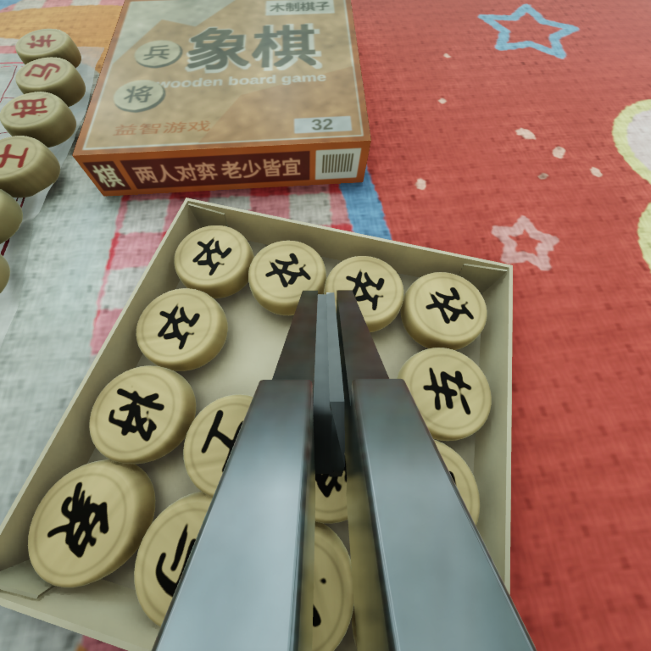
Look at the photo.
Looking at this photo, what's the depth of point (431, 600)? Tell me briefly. In this image, the depth of point (431, 600) is roughly 0.018 m.
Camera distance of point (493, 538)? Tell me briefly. Measured from the camera, point (493, 538) is 0.074 m away.
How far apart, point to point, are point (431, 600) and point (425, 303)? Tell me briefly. The Euclidean distance from point (431, 600) to point (425, 303) measures 0.089 m.
